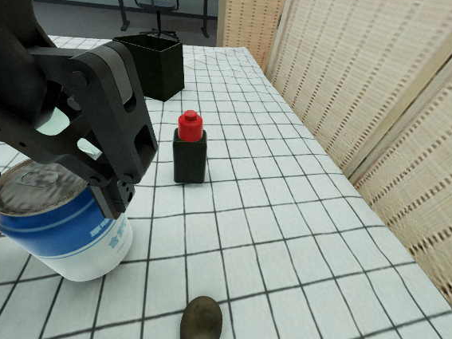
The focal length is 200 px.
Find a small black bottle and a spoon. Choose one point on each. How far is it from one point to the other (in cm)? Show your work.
Small black bottle: pixel (183, 160), depth ≈ 24.4 cm
Spoon: pixel (209, 325), depth ≈ 16.8 cm
Offset across the image ≈ 14.2 cm
Depth offset = 24.4 − 16.8 = 7.6 cm
Distance = √(offset across the image² + depth offset²) = √(14.2² + 7.6²) = 16.1 cm
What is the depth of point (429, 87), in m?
0.386
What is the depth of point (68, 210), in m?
0.124
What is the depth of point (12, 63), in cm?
6.6
